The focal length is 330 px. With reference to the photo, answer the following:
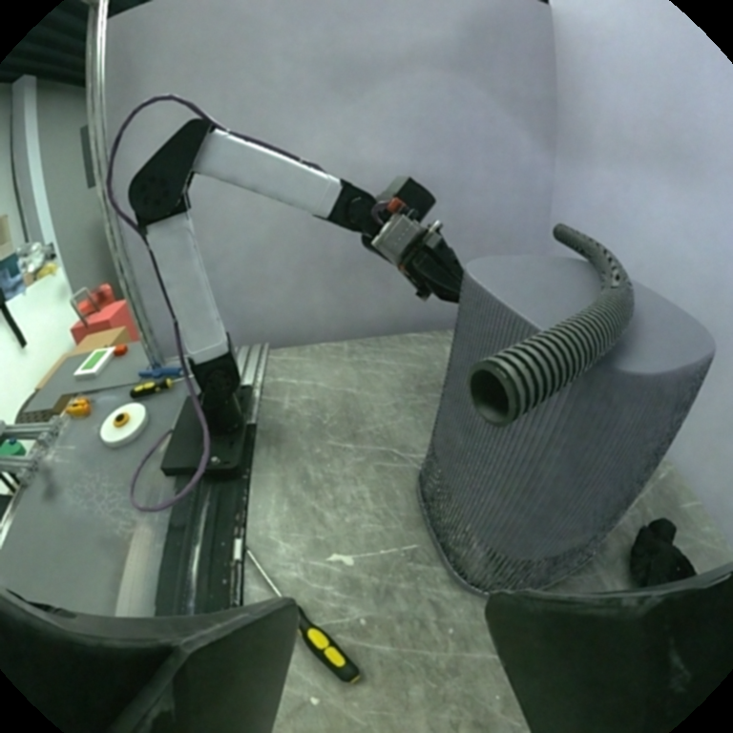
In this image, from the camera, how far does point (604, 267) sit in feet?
0.68

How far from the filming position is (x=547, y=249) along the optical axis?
721 millimetres

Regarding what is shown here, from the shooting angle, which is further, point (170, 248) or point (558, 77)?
point (558, 77)

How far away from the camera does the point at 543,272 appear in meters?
0.25

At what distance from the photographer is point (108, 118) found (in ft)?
1.29

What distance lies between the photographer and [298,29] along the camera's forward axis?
387 mm

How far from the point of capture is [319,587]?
1.028 feet

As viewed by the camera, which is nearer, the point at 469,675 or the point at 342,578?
the point at 469,675

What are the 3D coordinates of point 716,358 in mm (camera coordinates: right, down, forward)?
(542, -13, 299)

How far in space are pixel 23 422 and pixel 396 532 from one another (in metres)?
1.77

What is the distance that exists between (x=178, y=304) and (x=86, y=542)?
399mm

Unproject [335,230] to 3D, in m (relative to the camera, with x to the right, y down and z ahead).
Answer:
(-0.066, -0.291, 0.657)

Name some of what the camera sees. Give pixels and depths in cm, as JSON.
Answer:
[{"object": "white box", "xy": [93, 364], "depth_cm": 69.4}, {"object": "white reel", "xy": [127, 430], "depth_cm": 50.1}, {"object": "mesh trash bin", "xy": [600, 450], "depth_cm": 15.9}, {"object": "dark grey ribbed tube", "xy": [499, 386], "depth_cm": 12.5}]

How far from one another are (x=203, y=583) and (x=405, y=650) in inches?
9.71

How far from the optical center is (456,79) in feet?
1.58

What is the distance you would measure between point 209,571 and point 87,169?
1.60 m

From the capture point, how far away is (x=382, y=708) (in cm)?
19.4

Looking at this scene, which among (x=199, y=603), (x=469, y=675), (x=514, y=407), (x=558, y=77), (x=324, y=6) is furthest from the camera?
(x=558, y=77)
